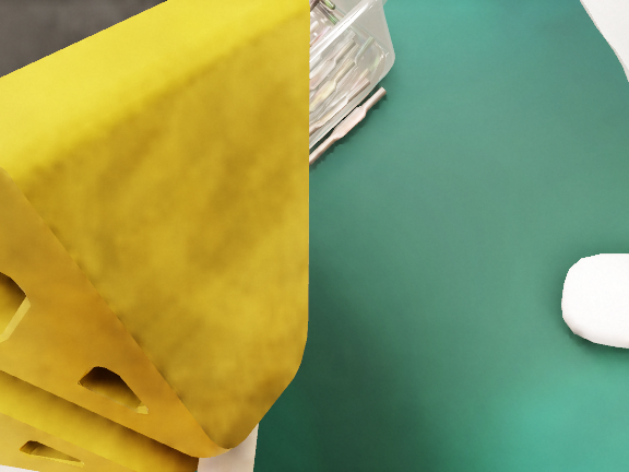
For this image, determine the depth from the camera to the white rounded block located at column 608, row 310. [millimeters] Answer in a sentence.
It's 173 mm away.

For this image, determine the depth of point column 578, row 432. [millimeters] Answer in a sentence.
It's 175 mm away.

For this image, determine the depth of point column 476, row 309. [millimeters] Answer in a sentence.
It's 199 mm away.

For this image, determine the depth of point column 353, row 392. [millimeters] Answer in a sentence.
It's 205 mm away.

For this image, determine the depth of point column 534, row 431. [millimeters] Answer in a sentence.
It's 180 mm away.

